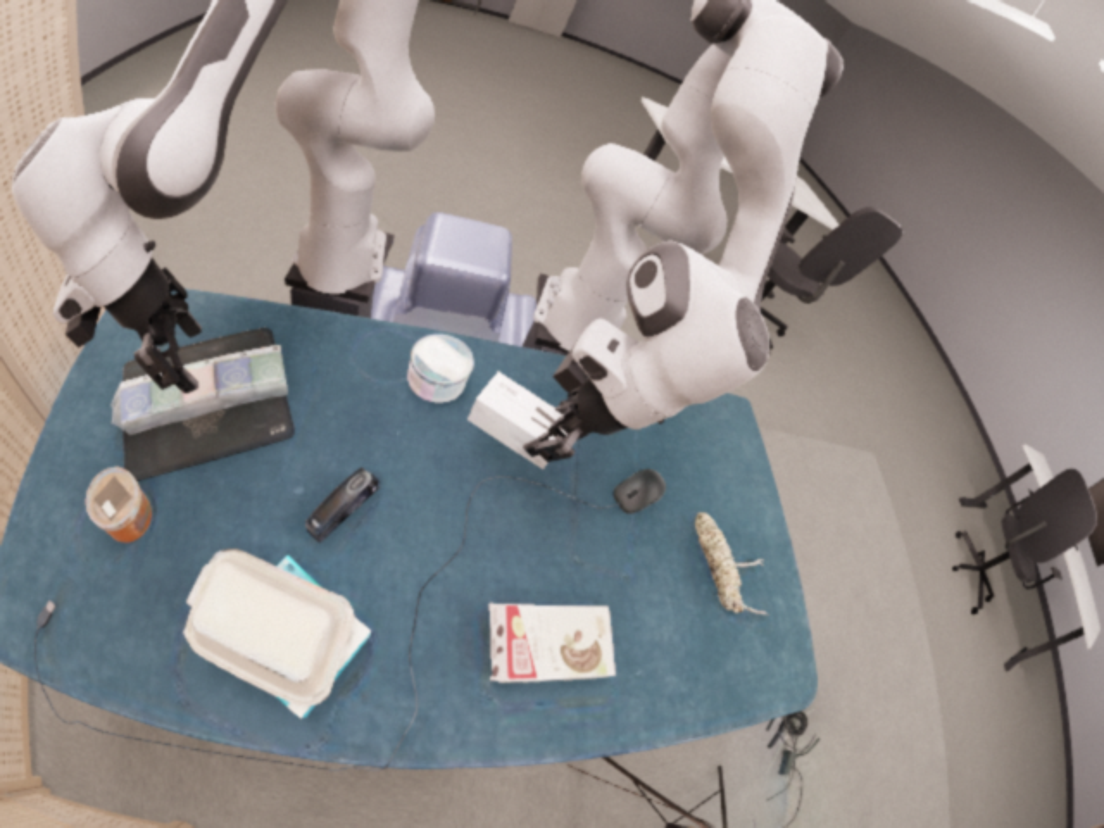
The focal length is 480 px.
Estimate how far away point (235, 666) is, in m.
0.393
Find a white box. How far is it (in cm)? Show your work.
Location: (506, 404)
Opposite edges: (503, 443), (535, 395)
Size in the image = √((535 − 503)² + (443 − 395)²) = 58 px
Physical size ≈ 8.0 cm
Depth = focal length × physical size ÷ size in the image = 480 × 8.0 ÷ 58 = 66.2 cm
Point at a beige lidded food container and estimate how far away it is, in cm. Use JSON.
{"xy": [240, 633], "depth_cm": 38.4}
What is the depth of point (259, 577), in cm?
43.2
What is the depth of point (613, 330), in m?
0.528
